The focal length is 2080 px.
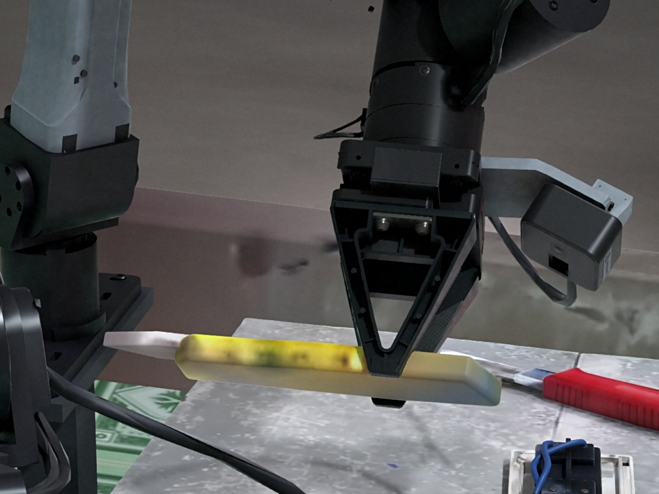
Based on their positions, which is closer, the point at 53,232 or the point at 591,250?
the point at 591,250

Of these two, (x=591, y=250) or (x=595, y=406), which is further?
(x=595, y=406)

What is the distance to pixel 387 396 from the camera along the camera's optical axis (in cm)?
96.6

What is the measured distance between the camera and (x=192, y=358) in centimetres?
95.4

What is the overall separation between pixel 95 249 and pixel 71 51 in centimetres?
15.4

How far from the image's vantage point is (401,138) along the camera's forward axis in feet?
3.203

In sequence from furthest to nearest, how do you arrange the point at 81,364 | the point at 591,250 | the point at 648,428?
the point at 81,364 > the point at 648,428 > the point at 591,250

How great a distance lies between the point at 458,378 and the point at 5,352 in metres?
0.352

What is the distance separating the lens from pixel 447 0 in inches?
38.36

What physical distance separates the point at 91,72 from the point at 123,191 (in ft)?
0.298

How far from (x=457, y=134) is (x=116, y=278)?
0.513 meters

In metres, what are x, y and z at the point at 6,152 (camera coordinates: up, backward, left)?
(0.059, -1.300, 0.201)

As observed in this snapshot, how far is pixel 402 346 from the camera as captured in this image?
941 millimetres

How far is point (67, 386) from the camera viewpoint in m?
0.690

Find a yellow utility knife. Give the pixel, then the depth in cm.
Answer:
(320, 371), 94.6 cm

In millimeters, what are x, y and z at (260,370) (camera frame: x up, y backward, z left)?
(-57, -955, 32)

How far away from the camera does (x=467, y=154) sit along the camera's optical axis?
94.4 centimetres

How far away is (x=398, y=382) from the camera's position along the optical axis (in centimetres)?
94.7

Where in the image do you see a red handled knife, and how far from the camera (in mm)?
(580, 387), 1255 mm
